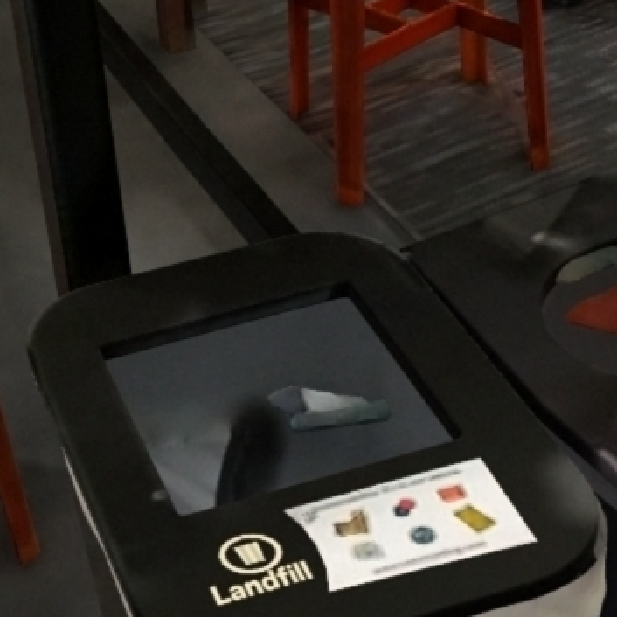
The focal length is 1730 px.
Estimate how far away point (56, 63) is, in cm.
115.8
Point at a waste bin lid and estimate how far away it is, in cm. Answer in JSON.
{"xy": [448, 532], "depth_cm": 99.0}
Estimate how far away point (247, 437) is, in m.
1.302
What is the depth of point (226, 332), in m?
1.264
